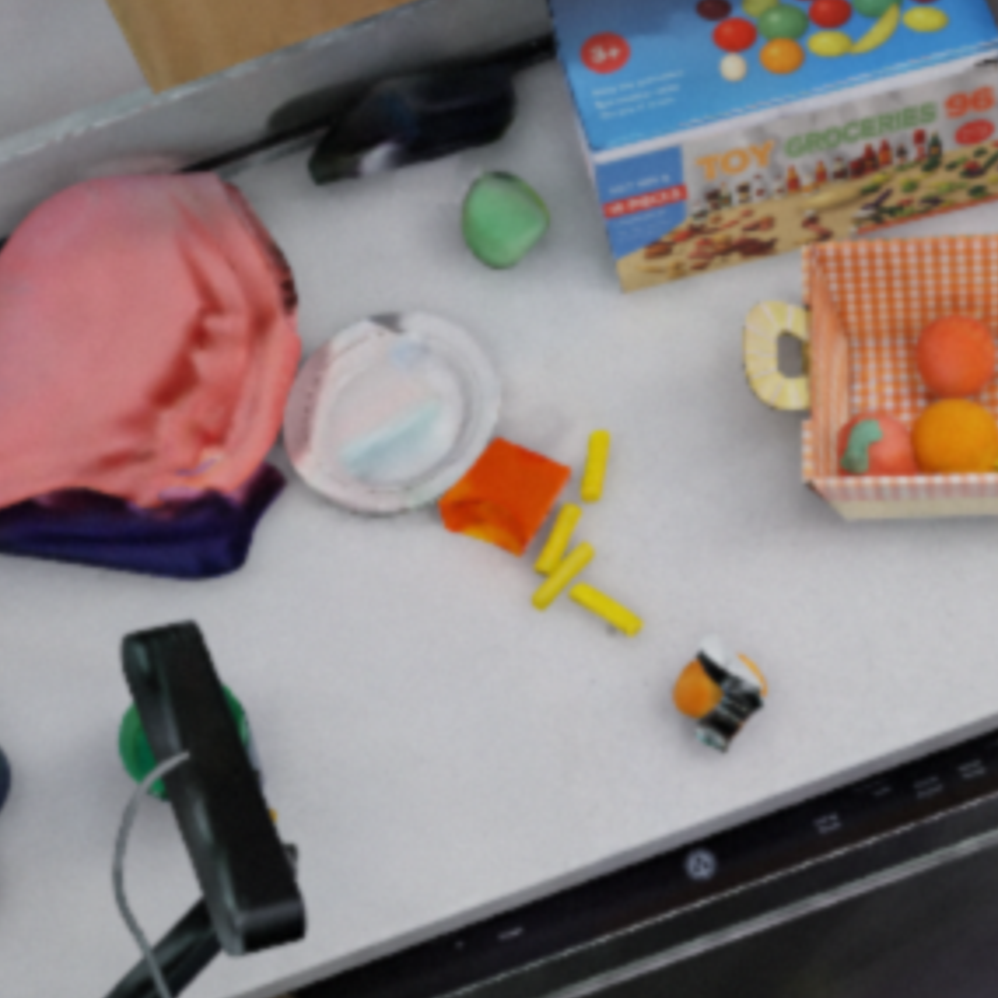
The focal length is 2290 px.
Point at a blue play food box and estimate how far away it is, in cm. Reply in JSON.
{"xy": [744, 99], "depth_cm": 149.6}
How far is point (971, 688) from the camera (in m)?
1.445
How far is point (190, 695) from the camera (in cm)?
112.3
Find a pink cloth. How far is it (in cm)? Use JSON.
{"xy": [180, 341], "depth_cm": 165.1}
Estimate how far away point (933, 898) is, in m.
1.637
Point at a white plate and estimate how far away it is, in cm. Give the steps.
Position in the image: (348, 435)
Edges: (311, 491), (470, 333)
Apparent size = sqrt((470 - 311)^2 + (491 - 333)^2) = 224 px
Physical size ≈ 16.0 cm
Depth = focal length * physical size / apparent size = 2290 * 16.0 / 224 = 163.6 cm
